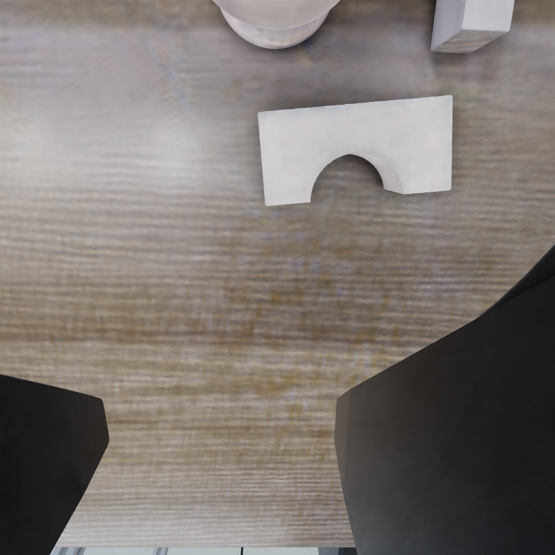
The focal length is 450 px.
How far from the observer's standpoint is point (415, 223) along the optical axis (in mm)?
180

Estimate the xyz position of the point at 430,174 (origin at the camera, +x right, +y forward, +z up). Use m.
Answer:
(0.050, 0.145, 0.033)

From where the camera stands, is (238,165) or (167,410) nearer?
(238,165)

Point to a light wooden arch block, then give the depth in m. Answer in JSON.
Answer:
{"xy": [296, 165], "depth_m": 0.144}

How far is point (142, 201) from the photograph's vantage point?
0.578 ft

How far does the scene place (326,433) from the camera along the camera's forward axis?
0.667ft

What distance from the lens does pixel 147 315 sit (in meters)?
0.188

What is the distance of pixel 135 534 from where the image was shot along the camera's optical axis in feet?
0.709

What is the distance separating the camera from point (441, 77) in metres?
0.166

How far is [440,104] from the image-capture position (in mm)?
140

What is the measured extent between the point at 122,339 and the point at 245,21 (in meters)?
0.132

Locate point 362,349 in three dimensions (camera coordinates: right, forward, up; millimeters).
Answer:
(37, 193, -31)

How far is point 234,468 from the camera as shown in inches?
8.16

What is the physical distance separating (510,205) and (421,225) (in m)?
0.036

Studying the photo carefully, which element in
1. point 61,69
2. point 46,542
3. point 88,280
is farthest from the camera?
point 88,280

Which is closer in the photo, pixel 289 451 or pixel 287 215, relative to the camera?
pixel 287 215

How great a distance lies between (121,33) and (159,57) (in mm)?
15

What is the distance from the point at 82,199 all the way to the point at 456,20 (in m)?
0.146
